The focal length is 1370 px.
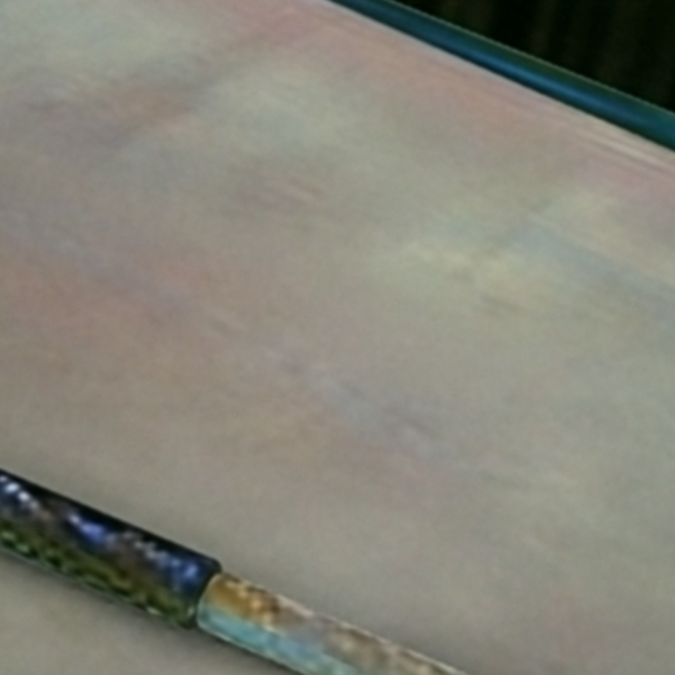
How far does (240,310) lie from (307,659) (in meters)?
0.090

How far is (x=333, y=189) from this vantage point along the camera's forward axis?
288 millimetres

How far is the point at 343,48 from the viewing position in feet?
1.090

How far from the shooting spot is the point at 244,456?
0.222m

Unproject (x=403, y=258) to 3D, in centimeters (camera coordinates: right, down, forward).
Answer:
(1.3, -1.5, 27.1)

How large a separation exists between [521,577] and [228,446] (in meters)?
0.052

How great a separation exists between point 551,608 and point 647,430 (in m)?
0.047

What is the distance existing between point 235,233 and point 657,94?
17.92 inches

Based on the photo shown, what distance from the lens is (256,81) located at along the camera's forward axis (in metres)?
0.319

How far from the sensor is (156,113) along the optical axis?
0.306 meters

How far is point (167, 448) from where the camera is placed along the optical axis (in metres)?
0.222

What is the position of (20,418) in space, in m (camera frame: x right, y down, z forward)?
(-0.052, 0.013, 0.223)

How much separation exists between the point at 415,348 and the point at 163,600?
0.271 feet

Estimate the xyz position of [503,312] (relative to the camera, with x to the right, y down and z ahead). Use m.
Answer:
(0.031, -0.005, 0.259)

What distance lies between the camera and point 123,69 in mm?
319

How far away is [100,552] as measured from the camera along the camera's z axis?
7.39 inches

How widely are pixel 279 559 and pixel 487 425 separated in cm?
5.0

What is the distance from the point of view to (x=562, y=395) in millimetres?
242
